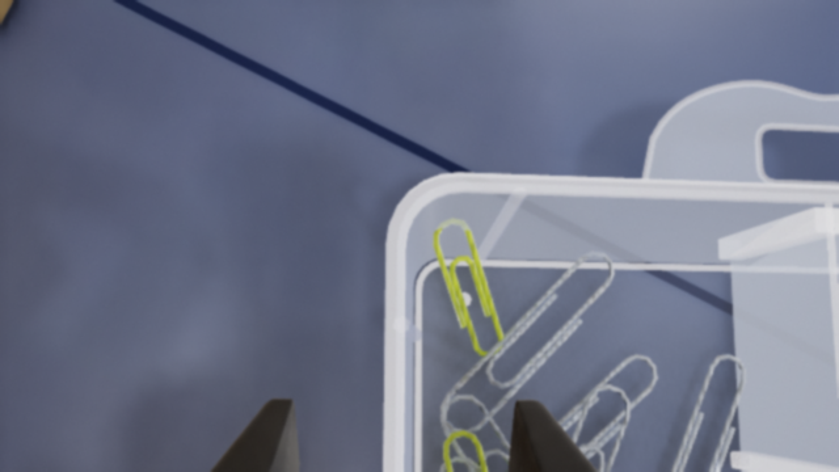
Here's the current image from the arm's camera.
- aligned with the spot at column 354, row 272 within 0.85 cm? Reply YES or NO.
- NO
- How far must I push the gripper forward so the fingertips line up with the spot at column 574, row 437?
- 3.8 cm
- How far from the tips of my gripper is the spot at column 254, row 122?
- 8.4 cm
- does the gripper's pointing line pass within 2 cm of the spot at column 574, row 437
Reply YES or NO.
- NO
